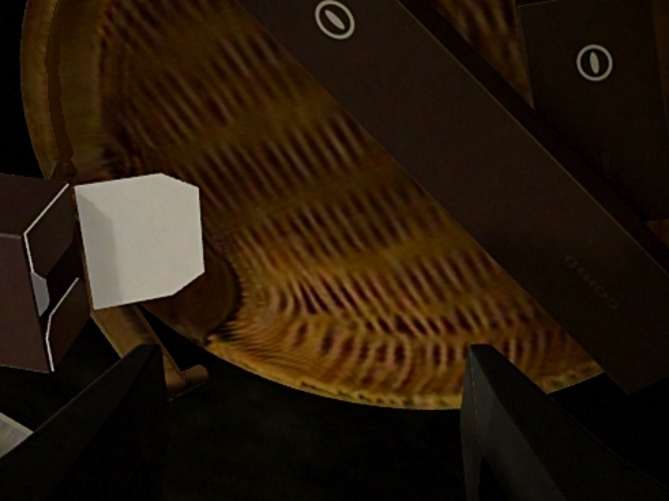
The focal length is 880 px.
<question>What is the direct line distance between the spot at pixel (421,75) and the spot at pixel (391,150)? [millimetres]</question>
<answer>Roughly 26 mm.</answer>
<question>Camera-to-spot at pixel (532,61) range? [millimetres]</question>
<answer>Roughly 237 mm.</answer>
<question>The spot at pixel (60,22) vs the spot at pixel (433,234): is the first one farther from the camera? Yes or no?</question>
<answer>No.</answer>
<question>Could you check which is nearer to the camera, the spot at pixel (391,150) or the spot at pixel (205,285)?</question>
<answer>The spot at pixel (391,150).</answer>
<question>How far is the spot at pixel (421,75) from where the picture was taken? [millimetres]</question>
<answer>Roughly 233 mm.</answer>
